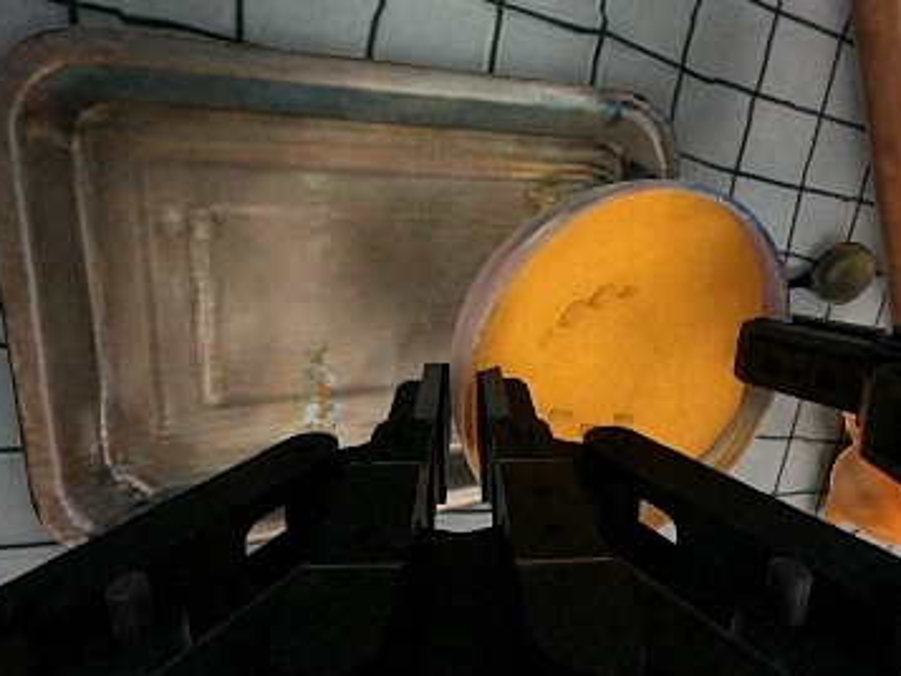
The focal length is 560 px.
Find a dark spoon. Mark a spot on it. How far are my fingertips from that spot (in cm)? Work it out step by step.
Where the fingertips would meet: pixel (462, 405), depth: about 15.3 cm
Dark spoon: pixel (826, 281), depth: about 32.1 cm
Forward = object depth - fingertip depth = 32.1 - 15.3 = 16.8 cm
Right of the fingertips: about 20.7 cm
Down from the fingertips: about -4.3 cm
Straight-line distance = sqrt(forward^2 + right^2 + down^2) = sqrt(16.8^2 + 20.7^2 + (-4.3)^2) = 27.0 cm
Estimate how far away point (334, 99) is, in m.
0.20
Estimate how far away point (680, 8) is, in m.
0.25
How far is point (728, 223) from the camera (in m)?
0.17
